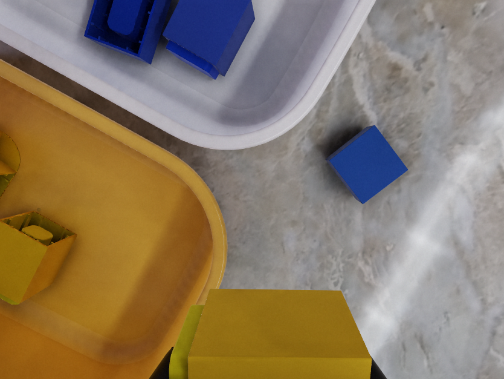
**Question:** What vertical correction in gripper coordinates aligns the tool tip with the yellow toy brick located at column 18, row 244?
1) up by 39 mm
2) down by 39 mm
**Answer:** 2)

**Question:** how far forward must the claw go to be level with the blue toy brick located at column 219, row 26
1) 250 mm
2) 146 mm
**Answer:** 2)

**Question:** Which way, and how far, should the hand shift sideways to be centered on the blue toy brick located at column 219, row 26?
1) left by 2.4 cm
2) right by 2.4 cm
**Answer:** 1)

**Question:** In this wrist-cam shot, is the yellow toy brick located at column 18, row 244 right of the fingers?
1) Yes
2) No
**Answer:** 2)

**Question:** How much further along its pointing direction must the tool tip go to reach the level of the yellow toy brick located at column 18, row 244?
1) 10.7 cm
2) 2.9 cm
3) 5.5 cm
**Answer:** 1)

